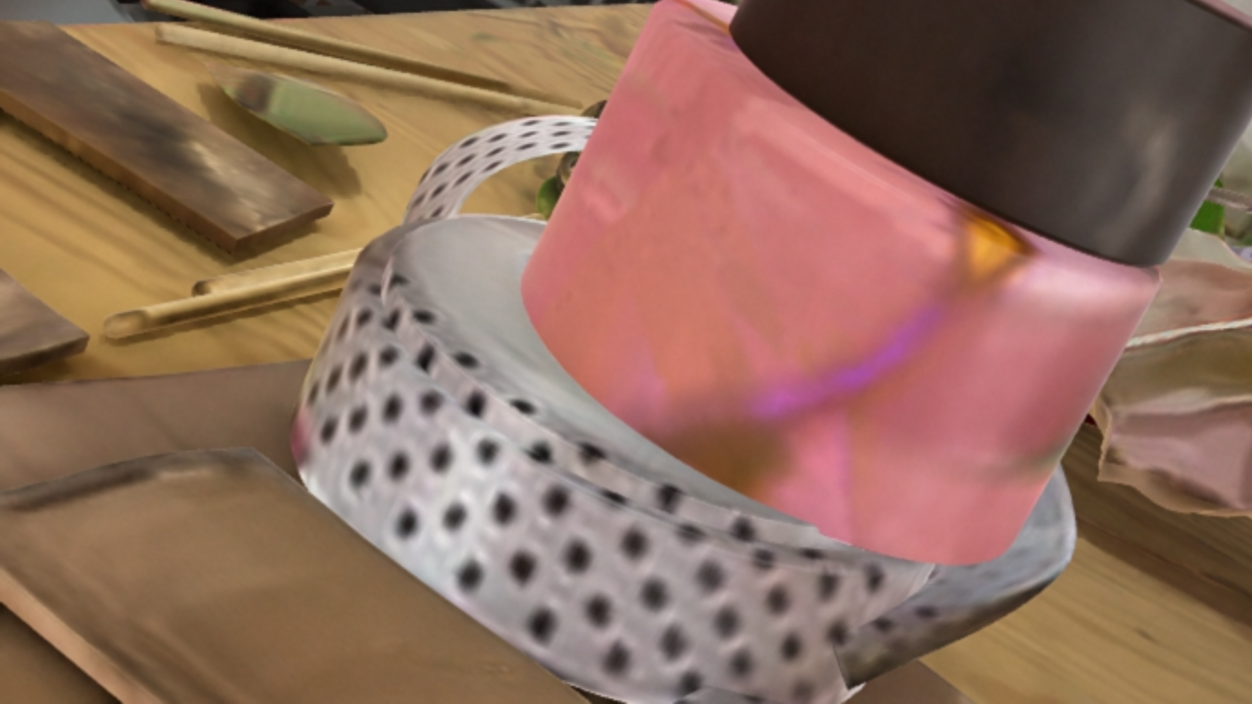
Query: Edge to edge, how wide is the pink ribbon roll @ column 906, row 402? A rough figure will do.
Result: About 4cm.
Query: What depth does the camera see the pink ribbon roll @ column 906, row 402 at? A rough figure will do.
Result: About 20cm.
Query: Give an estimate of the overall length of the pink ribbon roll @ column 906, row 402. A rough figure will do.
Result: About 7cm.
